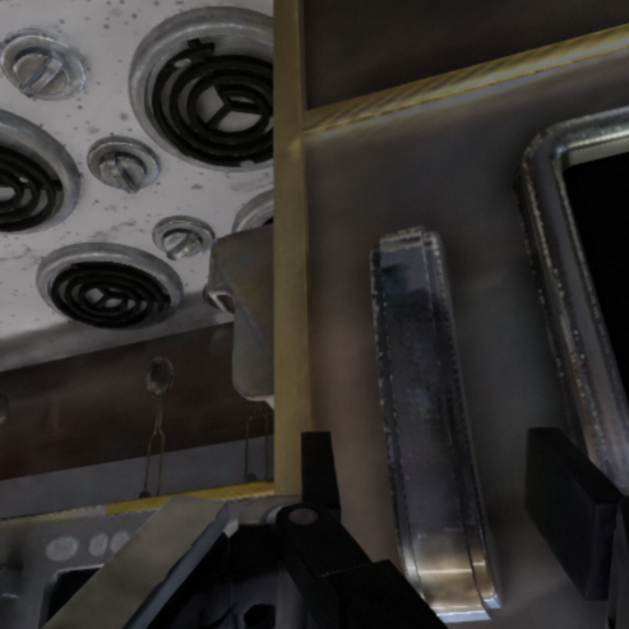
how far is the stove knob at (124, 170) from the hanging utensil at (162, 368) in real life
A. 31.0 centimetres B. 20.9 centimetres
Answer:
B.
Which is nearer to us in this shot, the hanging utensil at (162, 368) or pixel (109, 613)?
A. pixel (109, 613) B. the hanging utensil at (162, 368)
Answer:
A.
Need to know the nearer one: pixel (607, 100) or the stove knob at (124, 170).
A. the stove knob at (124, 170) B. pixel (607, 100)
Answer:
B.
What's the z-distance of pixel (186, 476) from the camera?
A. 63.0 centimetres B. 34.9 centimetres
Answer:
A.
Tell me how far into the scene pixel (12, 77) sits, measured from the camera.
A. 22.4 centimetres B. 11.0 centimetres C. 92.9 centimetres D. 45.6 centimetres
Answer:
D.
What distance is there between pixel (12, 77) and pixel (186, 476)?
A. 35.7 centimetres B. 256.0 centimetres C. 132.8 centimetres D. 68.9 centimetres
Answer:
A.
